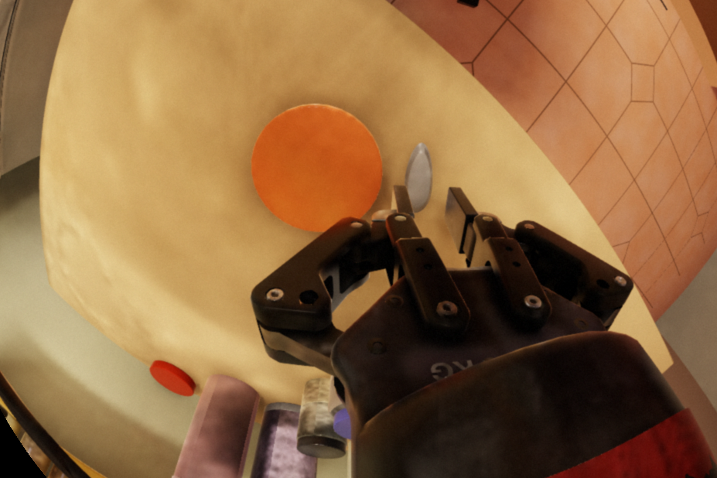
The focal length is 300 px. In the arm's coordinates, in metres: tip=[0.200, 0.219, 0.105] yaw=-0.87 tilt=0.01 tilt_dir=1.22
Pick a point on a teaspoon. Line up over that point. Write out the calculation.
Teaspoon: at (421, 169)
Going straight down, the gripper lands at: (418, 181)
Offset right in the image ~ 0.001 m
Offset up in the image ~ 0.009 m
Image right, in the arm's axes = (cos(yaw), sin(yaw)) = (cos(-0.87), sin(-0.87)) = (0.645, -0.764)
Image up, in the arm's axes = (-sin(yaw), cos(yaw)) = (0.764, 0.645)
Move = offset right * image right + offset up * image up = 0.001 * (0.645, -0.764) + 0.009 * (0.764, 0.645) = (0.008, 0.005) m
Goal = tip + move = (0.200, 0.219) + (0.008, 0.005) = (0.208, 0.224) m
Length of the move = sqrt(0.008**2 + 0.005**2) = 0.009 m
Lined up before moving (within 0.02 m)? 0.009 < 0.02, so yes
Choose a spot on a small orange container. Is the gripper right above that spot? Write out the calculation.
Small orange container: at (313, 171)
Going straight down, the gripper lands at: (418, 181)
Offset right in the image ~ -0.064 m
Offset up in the image ~ 0.013 m
Image right, in the arm's axes = (cos(yaw), sin(yaw)) = (cos(-0.87), sin(-0.87)) = (0.645, -0.764)
Image up, in the arm's axes = (-sin(yaw), cos(yaw)) = (0.764, 0.645)
Move = offset right * image right + offset up * image up = -0.064 * (0.645, -0.764) + 0.013 * (0.764, 0.645) = (-0.031, 0.057) m
Goal = tip + move = (0.200, 0.219) + (-0.031, 0.057) = (0.169, 0.276) m
Length of the move = sqrt((-0.031)**2 + 0.057**2) = 0.065 m
Lined up (within 0.02 m)? 0.065 >= 0.02, so no
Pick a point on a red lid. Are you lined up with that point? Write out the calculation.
Red lid: at (159, 370)
Going straight down, the gripper lands at: (418, 181)
Offset right in the image ~ -0.315 m
Offset up in the image ~ -0.279 m
Image right, in the arm's axes = (cos(yaw), sin(yaw)) = (cos(-0.87), sin(-0.87)) = (0.645, -0.764)
Image up, in the arm's axes = (-sin(yaw), cos(yaw)) = (0.764, 0.645)
Move = offset right * image right + offset up * image up = -0.315 * (0.645, -0.764) + (-0.279) * (0.764, 0.645) = (-0.416, 0.061) m
Goal = tip + move = (0.200, 0.219) + (-0.416, 0.061) = (-0.216, 0.280) m
Length of the move = sqrt((-0.416)**2 + 0.061**2) = 0.420 m
Lined up (within 0.02 m)? 0.420 >= 0.02, so no
